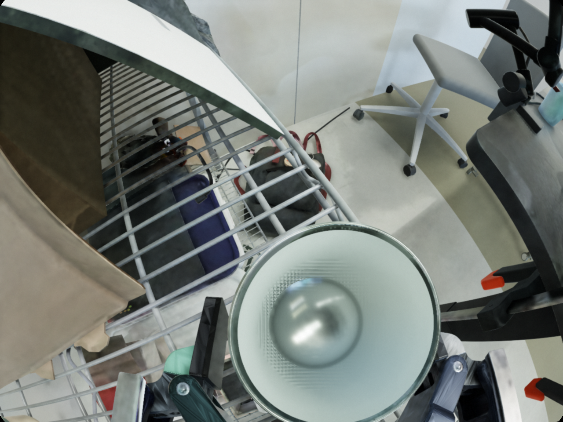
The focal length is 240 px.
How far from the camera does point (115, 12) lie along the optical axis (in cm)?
9.3

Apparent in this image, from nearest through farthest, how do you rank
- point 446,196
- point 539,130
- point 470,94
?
1. point 539,130
2. point 470,94
3. point 446,196

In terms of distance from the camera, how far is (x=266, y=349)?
3.95 inches

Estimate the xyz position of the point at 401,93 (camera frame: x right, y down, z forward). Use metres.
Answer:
(0.693, -0.678, 1.155)

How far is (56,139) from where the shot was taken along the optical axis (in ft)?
0.374

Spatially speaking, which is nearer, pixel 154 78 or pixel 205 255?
pixel 154 78

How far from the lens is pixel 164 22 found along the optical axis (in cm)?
18.3

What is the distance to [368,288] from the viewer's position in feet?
0.373

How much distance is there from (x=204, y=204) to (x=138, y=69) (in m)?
0.542

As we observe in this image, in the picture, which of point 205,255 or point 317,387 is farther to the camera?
point 205,255

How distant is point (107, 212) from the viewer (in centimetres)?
58.2

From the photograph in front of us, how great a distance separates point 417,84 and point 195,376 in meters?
1.905

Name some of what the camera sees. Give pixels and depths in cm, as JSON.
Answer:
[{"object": "white board", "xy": [125, 40], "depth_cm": 7.6}, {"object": "metallic container", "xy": [333, 319], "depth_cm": 12.9}]

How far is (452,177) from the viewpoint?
3.372ft

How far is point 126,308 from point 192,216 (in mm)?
297

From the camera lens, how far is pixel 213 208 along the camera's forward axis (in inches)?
23.57

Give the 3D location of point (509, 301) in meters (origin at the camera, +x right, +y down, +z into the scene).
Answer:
(0.225, 0.090, 0.148)

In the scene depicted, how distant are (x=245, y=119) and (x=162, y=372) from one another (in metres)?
0.481
